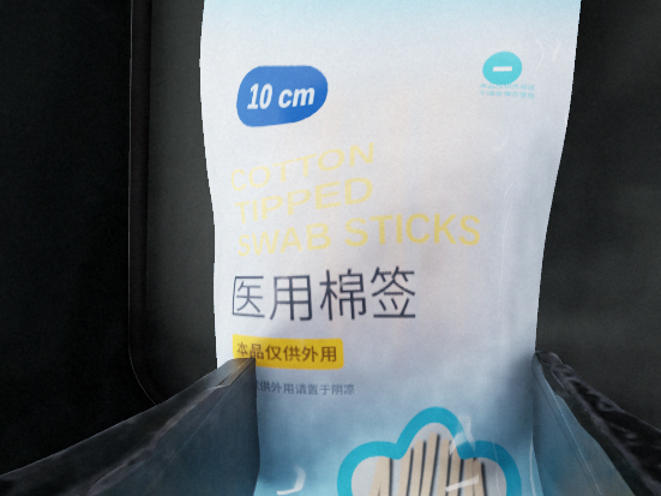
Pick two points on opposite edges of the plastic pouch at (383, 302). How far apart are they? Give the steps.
Physical span ≈ 7.5 cm
Edges: (213, 295), (537, 310)
Span in the image = √((537 − 213)² + (310 − 295)²) = 324 px
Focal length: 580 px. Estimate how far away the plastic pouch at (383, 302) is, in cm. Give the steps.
Depth = focal length × physical span / span in the image = 580 × 7.5 / 324 = 13.4 cm
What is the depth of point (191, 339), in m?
0.213
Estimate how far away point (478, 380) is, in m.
0.128
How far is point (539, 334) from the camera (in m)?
0.203
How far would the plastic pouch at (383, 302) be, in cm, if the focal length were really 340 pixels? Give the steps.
Depth = focal length × physical span / span in the image = 340 × 7.5 / 324 = 7.9 cm
